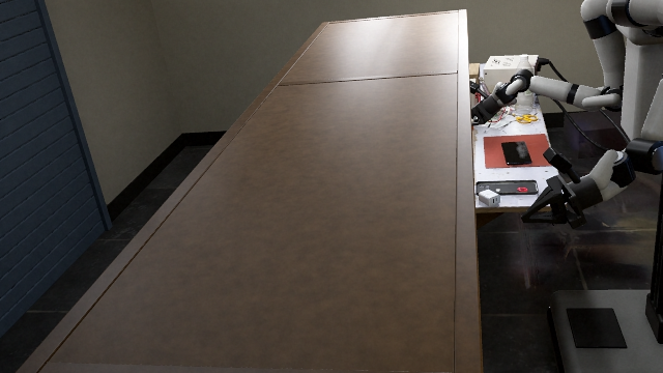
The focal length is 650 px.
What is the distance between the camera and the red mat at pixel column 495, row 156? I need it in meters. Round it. Around 2.1 metres.
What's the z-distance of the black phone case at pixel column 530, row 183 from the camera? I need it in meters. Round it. Around 1.9 metres.
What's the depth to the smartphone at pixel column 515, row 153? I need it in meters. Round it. Around 2.1 metres.
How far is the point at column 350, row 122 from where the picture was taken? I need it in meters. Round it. Around 1.3 metres.
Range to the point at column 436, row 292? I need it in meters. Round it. Around 0.8 metres.
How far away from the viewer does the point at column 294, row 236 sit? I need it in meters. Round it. Around 0.9 metres.
